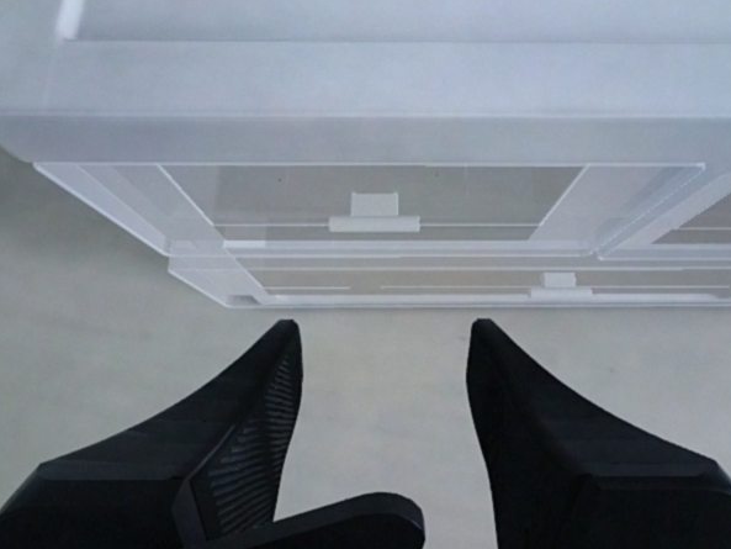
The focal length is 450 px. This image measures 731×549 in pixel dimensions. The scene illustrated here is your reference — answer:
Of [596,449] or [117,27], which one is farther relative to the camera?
[117,27]

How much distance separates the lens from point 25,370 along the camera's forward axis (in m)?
0.32

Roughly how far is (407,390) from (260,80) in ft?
0.80

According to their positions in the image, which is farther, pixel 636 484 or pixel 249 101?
pixel 249 101

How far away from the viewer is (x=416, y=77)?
97 millimetres

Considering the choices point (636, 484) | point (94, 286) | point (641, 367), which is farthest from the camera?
point (94, 286)

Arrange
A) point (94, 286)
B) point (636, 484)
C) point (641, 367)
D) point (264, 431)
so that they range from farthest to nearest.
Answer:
1. point (94, 286)
2. point (641, 367)
3. point (264, 431)
4. point (636, 484)

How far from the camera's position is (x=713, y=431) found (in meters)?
0.28

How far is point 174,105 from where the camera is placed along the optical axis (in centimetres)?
9.7

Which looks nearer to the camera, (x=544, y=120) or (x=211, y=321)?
(x=544, y=120)

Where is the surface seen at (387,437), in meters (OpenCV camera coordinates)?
(0.015, 0.109, 0.295)

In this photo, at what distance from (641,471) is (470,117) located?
7.2 cm

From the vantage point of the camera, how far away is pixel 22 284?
342 millimetres

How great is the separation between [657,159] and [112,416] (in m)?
0.34

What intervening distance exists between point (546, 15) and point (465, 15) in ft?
0.06

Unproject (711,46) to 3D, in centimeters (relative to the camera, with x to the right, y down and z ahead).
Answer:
(7.6, -5.0, 9.6)

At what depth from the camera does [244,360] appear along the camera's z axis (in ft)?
0.32

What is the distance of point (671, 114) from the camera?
0.09m

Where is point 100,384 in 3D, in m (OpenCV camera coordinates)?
(-0.180, 0.076, 0.316)

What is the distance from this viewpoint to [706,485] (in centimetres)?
5.1

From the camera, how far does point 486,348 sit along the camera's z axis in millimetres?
102

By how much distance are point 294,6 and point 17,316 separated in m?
0.34
